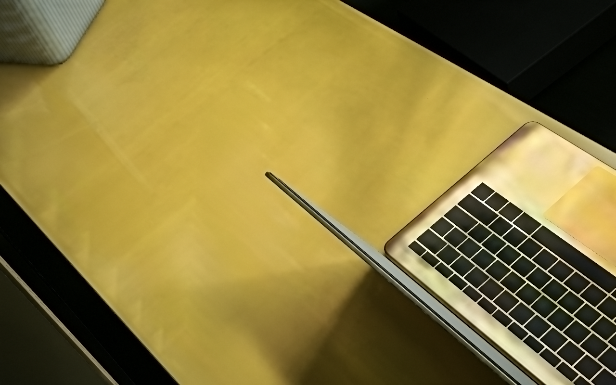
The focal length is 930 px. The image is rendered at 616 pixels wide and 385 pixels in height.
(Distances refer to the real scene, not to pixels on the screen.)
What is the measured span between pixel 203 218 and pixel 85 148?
0.689 ft

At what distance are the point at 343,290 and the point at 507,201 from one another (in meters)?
0.179

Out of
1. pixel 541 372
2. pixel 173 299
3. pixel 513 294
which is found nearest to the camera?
pixel 541 372

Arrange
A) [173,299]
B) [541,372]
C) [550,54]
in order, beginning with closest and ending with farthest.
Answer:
[541,372], [173,299], [550,54]

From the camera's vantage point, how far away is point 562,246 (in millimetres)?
844

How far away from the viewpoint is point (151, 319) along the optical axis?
0.929m

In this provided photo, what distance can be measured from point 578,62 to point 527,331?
1272mm

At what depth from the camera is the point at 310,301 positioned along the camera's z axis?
2.929 feet

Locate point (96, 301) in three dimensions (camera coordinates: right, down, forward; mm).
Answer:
(-442, 227, 1940)

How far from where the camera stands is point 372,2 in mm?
2295

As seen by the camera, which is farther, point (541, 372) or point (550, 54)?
point (550, 54)

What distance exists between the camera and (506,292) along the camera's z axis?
2.722 feet

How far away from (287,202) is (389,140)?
0.129 m

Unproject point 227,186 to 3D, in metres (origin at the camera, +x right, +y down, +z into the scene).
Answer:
(-0.088, -0.006, 1.013)

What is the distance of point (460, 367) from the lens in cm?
81.0

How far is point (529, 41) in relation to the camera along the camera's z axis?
1.900 meters

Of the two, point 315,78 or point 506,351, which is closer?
point 506,351

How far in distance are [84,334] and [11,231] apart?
410 mm

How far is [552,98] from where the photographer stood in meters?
1.954

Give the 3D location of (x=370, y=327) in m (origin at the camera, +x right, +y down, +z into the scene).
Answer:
(0.058, 0.125, 0.858)

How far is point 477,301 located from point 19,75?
717 mm

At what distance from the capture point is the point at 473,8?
2.003 metres

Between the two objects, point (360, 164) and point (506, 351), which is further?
point (360, 164)
